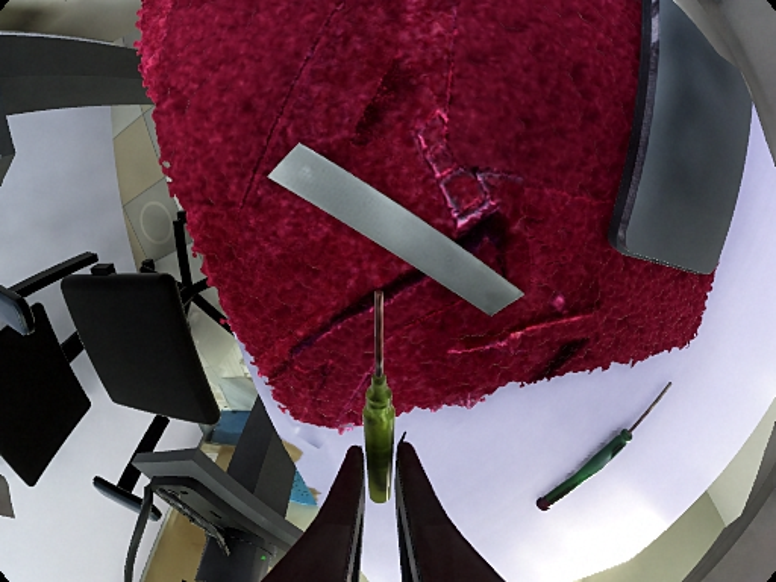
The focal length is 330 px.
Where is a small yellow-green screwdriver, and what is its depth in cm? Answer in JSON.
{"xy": [385, 417], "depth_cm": 8.1}
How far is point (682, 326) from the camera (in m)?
0.135
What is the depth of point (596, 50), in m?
0.080
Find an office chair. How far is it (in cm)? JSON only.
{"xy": [105, 314], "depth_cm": 59.8}
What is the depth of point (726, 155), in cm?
7.9
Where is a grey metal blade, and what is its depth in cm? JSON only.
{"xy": [387, 215], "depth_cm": 11.0}
